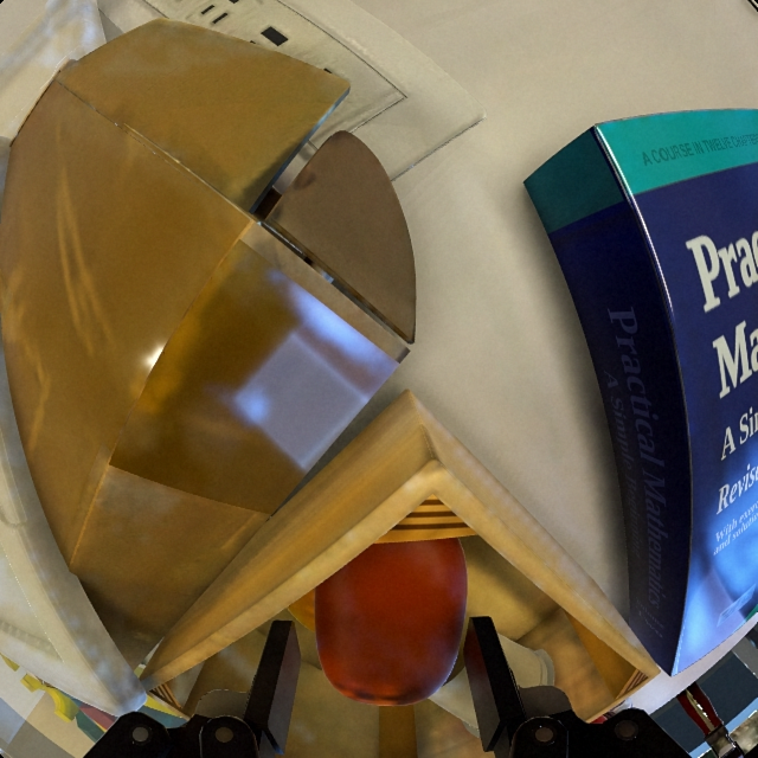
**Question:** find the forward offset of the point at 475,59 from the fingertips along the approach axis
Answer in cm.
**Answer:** Roughly 3.9cm.

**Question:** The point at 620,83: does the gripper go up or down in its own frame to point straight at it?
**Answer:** Up.

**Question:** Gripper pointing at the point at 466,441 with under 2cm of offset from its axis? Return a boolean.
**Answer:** False

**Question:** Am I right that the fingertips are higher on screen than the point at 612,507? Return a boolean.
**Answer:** False.

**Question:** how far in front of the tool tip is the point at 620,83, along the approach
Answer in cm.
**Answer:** Roughly 3.9cm.

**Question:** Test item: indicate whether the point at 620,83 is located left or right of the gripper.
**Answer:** Right.

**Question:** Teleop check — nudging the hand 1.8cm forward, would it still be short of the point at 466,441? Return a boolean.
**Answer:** True

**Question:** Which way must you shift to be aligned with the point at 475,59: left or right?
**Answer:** Right.

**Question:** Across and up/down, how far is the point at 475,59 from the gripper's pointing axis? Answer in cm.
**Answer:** Right: 3.6cm; up: 19.7cm.

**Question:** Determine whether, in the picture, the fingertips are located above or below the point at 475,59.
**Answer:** Below.

